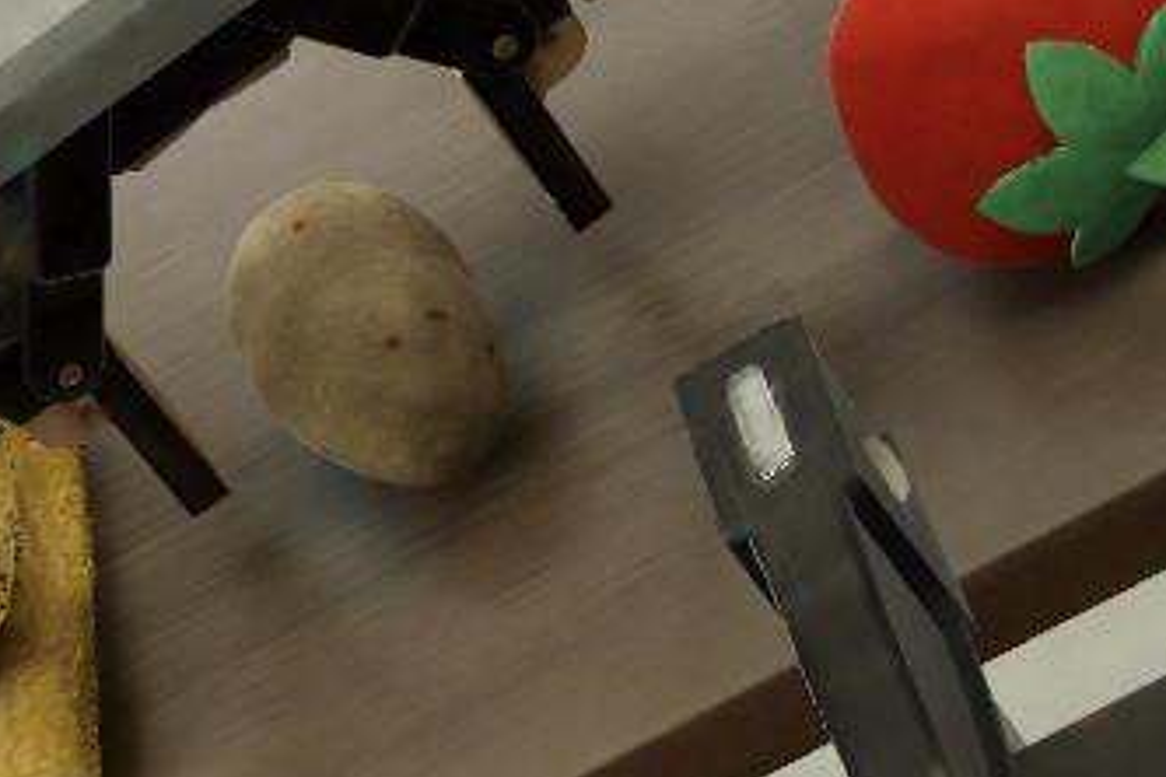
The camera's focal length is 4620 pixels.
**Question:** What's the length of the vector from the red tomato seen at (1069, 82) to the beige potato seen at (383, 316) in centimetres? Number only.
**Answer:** 11.6

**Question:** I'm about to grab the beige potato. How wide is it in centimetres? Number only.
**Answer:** 3.8

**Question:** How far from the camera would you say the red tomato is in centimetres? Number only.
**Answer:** 64.4

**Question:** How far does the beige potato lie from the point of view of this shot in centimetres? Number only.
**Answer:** 70.9

